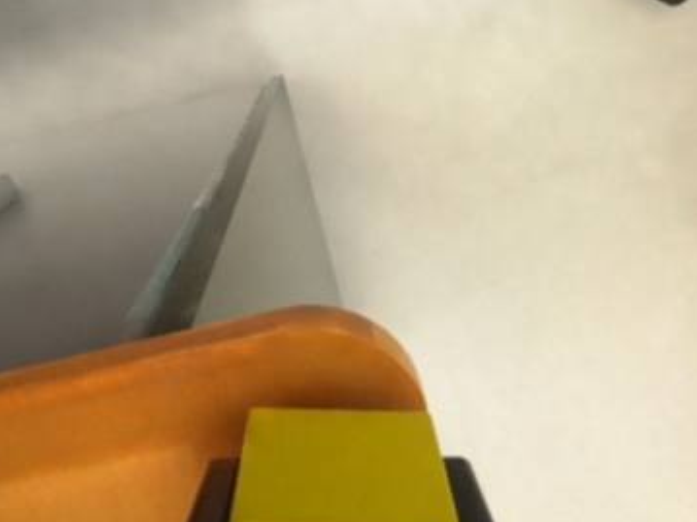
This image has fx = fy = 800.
Could you estimate how far the surface at (587,121) is from the camera? (Unit: cm) A rough figure will do. Use a full sentence.
=> The z-distance from the camera to the surface at (587,121) is 70 cm.
Is the surface at (597,196) nearer to the point the photo was taken from than the surface at (249,239)?
=> No
How much more depth does the surface at (393,0) have than the surface at (185,396)? (Unit: cm) A rough figure will do. Use a full sentence.
=> The offset in depth of the surface at (393,0) relative to the surface at (185,396) is 53 cm.
How far does the surface at (55,449) lie from the point of view of this shot? (Unit: cm) A rough figure will do. Use a full sentence.
=> The z-distance from the camera to the surface at (55,449) is 14 cm.
What's the camera depth reading for the surface at (63,18)? (Unit: cm) A rough figure will do. Use a full sentence.
=> The surface at (63,18) appears at a camera distance of 66 cm.
Checking: how far is the surface at (63,18) from the surface at (185,396)? (Unit: cm) A rough figure will do. Use a full sentence.
=> Going straight from the surface at (63,18) to the surface at (185,396) covers 61 cm.
